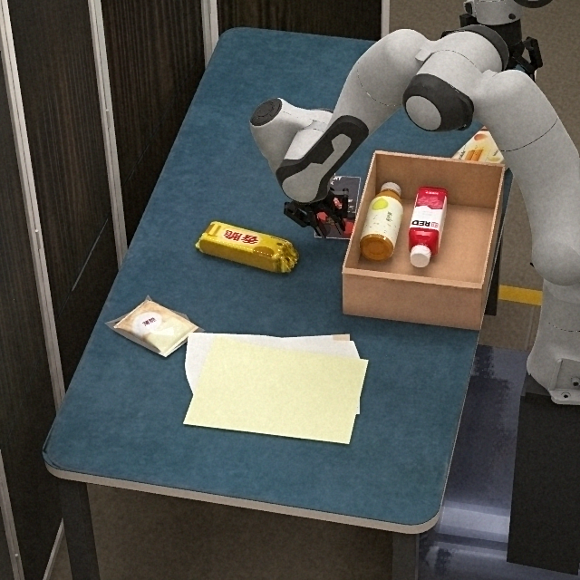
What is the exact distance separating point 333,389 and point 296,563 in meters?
0.755

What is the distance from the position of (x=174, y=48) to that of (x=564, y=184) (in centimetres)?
132.9

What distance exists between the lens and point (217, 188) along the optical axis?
3.770 m

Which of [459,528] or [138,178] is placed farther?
[138,178]

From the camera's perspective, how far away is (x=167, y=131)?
4177 mm

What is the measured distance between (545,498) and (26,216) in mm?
1111

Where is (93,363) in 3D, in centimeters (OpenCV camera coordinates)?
(-35.9, 13.5, 339.9)

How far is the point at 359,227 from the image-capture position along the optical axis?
11.632 feet

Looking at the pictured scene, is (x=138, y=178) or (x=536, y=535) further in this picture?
(x=138, y=178)

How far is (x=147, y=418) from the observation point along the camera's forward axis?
329.4 centimetres

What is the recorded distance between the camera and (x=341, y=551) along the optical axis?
3986mm

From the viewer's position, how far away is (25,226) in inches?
138.75

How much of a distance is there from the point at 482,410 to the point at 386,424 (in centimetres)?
68.5

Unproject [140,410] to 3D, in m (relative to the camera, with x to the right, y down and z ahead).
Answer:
(-0.267, 0.214, 3.309)

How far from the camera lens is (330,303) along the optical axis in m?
3.506

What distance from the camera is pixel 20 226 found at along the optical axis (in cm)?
348.7

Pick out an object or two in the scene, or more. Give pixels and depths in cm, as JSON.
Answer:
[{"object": "beige snack bag", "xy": [148, 333], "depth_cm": 341.8}, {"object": "red juice bottle", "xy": [436, 208], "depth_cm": 360.3}, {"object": "orange juice bottle", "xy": [389, 212], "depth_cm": 359.1}, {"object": "yellow snack packet", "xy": [224, 236], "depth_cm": 359.3}, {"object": "white paper sheets", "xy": [335, 343], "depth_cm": 342.2}, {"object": "pale yellow paper", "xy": [252, 393], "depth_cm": 332.7}]

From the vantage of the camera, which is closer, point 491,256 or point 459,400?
point 459,400
